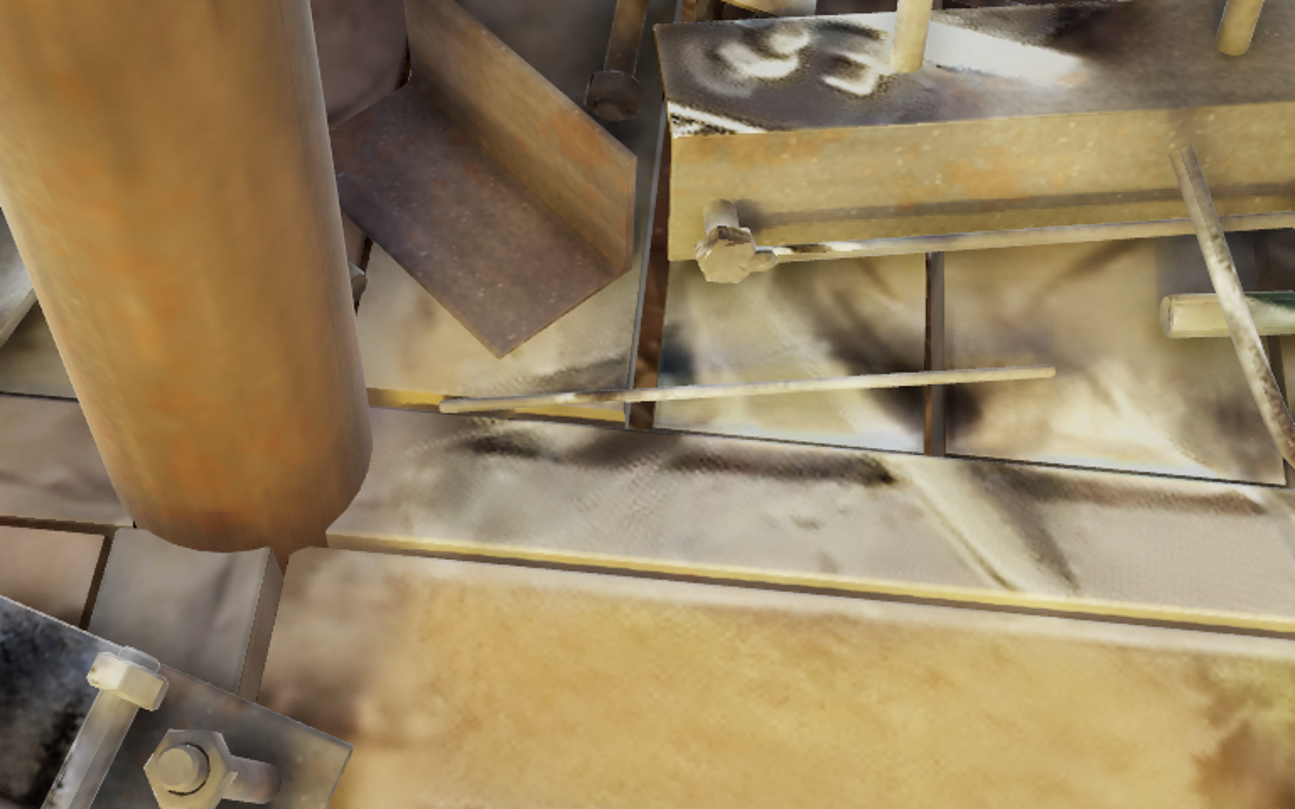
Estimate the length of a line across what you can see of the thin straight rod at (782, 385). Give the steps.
Actual size ≈ 14.0 cm
Edges: (440, 406), (1055, 370)
Apparent size = sqrt((1055 - 440)^2 + (406 - 370)^2) = 616 px
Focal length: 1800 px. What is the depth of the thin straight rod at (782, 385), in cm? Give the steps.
Distance from the camera = focal length * actual size / apparent size = 1800 * 14.0 / 616 = 40.9 cm
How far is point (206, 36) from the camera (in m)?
0.26
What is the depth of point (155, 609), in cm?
36.9
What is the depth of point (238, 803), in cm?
34.0
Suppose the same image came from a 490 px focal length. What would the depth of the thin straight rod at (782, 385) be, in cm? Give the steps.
Distance from the camera = focal length * actual size / apparent size = 490 * 14.0 / 616 = 11.1 cm
